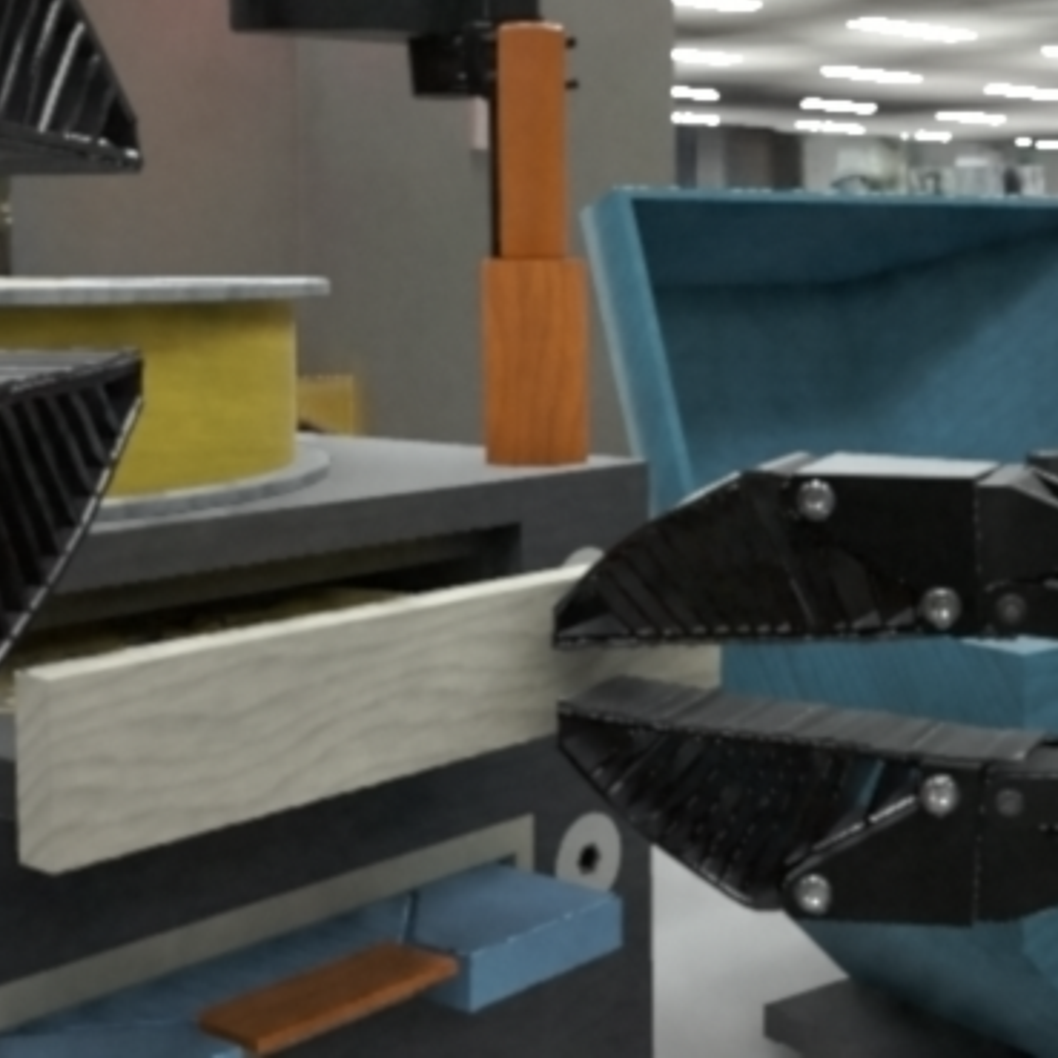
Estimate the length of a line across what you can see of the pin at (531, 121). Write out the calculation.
True size ≈ 5.0 cm
Edge pixels: (530, 23), (534, 260)
Size in pixels = sqrt((534 - 530)^2 + (260 - 23)^2) = 237 px
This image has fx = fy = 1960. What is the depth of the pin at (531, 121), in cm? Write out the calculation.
Distance from the camera = focal length * true size / size in pixels = 1960 * 5.0 / 237 = 41.4 cm
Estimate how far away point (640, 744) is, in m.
0.328
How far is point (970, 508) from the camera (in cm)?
29.7
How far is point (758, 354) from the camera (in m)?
0.635
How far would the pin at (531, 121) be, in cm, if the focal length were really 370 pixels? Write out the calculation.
Distance from the camera = focal length * true size / size in pixels = 370 * 5.0 / 237 = 7.8 cm
